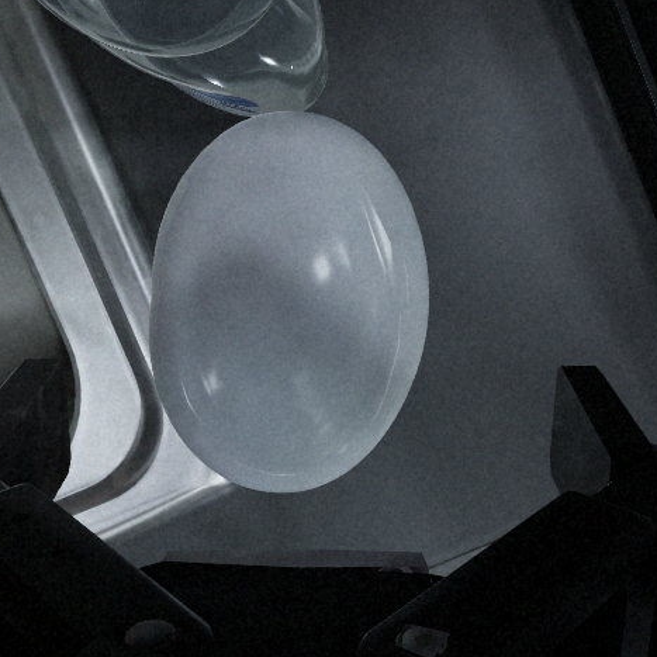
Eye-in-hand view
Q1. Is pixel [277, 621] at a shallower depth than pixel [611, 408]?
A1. Yes.

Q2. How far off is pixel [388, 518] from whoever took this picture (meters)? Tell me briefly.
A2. Looking through the camera, pixel [388, 518] is about 0.409 m away.

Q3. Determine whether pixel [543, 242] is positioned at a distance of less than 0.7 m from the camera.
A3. Yes.

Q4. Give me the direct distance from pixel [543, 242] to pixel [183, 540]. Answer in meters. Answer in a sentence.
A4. The real-world distance between pixel [543, 242] and pixel [183, 540] is approximately 0.182 m.

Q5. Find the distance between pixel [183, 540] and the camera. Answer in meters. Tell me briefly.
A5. The camera depth at pixel [183, 540] is 0.410 m.

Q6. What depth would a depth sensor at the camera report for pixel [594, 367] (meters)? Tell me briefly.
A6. The distance from the camera to pixel [594, 367] is 0.178 m.

